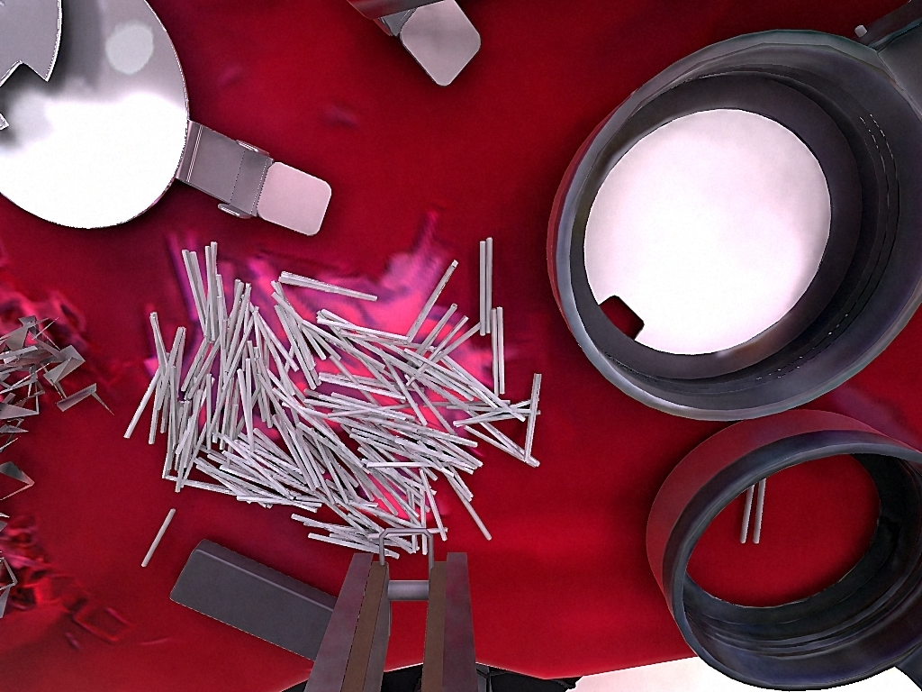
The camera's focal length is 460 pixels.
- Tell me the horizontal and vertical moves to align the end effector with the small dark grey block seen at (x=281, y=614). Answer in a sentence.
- Lining the jaws up with the small dark grey block seen at (x=281, y=614) requires a translation of 4.3 cm to the left and 4.4 cm down.
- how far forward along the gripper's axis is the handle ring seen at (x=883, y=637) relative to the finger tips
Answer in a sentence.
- Ignoring sideways offset, the handle ring seen at (x=883, y=637) is ahead of the fingertips along the tool axis by 2.0 cm.
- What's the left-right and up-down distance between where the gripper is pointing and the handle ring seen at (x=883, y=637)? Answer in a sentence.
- Depth aside, aligning with the handle ring seen at (x=883, y=637) needs a move of 12.1 cm to the right and 3.7 cm down.
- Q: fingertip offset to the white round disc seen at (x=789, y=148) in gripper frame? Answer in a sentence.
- I can touch the white round disc seen at (x=789, y=148) with my fingertips by moving 8.0 cm to the right, 8.3 cm up and 3.7 cm forward.
